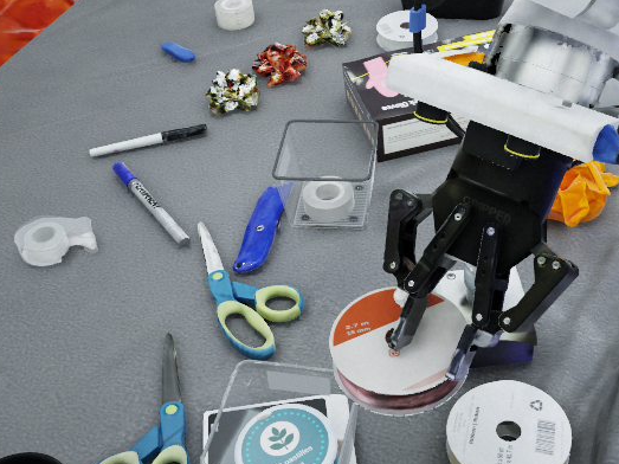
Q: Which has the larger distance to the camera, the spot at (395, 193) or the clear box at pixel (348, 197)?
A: The clear box at pixel (348, 197).
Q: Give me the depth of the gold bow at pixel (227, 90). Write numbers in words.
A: One hundred eleven centimetres.
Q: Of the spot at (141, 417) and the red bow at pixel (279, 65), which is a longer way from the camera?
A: The red bow at pixel (279, 65).
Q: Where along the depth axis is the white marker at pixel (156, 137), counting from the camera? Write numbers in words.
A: One hundred seven centimetres.
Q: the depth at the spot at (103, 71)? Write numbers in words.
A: One hundred twenty-two centimetres.
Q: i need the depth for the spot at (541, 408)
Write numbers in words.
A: Seventy-two centimetres.
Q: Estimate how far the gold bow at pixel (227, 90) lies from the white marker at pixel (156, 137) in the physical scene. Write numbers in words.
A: Eleven centimetres.
